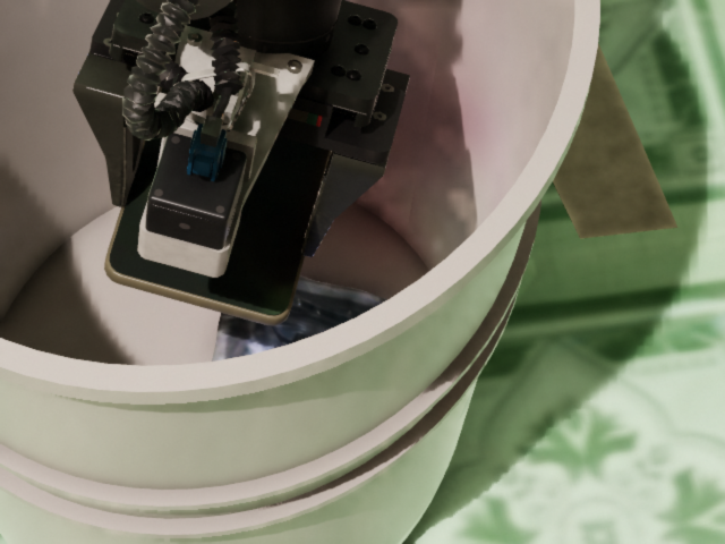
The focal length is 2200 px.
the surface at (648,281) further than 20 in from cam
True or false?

true

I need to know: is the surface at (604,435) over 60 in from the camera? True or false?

false

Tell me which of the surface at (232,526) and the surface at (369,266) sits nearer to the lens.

The surface at (232,526), I think.

